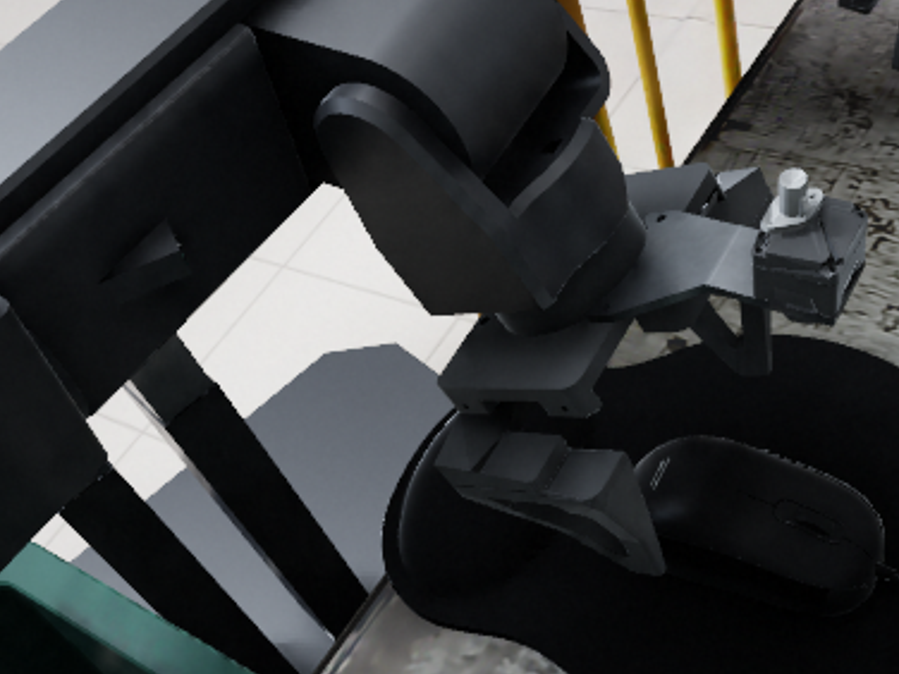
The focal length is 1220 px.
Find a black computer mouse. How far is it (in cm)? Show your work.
Pixel: (725, 505)
Opposite edges: (743, 602), (780, 456)
Span in the image = √((780 - 743)² + (602 - 456)²) = 151 px
Actual span ≈ 5.7 cm
Depth = focal length × actual span / span in the image = 1220 × 5.7 / 151 = 46.1 cm
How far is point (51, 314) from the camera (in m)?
0.31
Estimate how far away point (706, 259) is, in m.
0.36
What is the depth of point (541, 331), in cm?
38.8
